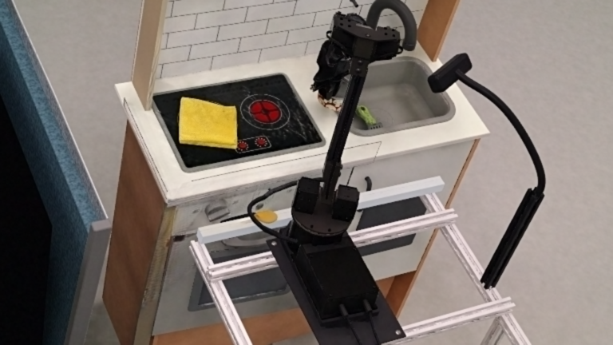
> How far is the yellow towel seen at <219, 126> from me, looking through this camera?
~2.11 m.
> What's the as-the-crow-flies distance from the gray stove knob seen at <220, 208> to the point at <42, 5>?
~1.41 m.
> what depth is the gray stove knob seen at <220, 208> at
~2.07 m.
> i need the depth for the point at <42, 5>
~3.25 m.
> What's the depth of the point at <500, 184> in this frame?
~3.16 m.
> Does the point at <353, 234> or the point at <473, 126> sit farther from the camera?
The point at <473, 126>.
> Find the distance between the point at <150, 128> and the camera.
~2.09 m.
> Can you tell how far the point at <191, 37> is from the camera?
~2.14 m.
